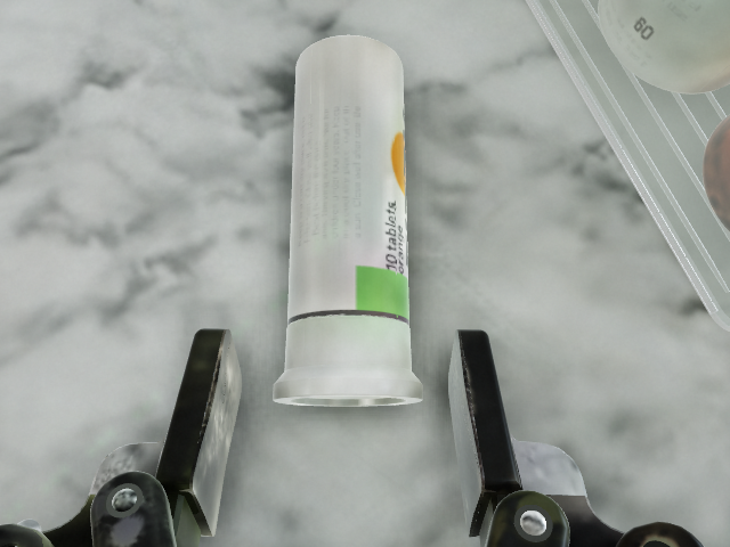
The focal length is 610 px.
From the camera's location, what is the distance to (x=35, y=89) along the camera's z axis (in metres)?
0.168

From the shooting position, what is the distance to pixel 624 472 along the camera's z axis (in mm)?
157

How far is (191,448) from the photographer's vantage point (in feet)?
0.358

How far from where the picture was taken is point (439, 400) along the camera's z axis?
15.7cm

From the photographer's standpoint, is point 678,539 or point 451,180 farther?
point 451,180

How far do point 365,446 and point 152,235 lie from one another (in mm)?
78

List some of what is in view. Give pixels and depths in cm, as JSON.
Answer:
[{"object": "white tube", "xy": [330, 254], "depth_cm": 13.3}]

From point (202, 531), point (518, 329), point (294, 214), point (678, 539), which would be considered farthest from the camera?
point (518, 329)

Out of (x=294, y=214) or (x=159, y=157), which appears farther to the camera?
(x=159, y=157)

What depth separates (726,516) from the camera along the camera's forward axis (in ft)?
0.515

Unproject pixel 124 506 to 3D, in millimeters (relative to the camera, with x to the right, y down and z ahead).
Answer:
(-38, 37, 97)

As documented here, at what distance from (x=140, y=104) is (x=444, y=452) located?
0.126 meters

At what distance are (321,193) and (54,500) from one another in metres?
0.096

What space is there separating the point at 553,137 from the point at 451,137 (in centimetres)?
3.1

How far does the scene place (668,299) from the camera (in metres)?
0.171

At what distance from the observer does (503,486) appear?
0.343 ft

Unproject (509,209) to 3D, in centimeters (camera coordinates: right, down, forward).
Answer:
(4.1, -1.8, 17.3)

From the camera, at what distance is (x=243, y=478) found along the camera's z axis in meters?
0.148
